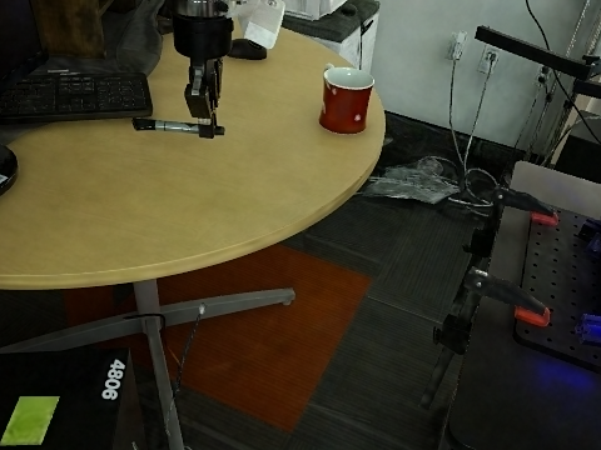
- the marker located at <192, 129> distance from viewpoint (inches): 30.9
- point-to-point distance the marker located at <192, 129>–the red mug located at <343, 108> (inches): 11.3
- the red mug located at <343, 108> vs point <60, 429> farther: red mug located at <343, 108>
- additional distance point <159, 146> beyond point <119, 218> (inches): 5.9
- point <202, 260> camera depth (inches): 27.4
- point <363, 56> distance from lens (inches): 87.9
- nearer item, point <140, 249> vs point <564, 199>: point <140, 249>
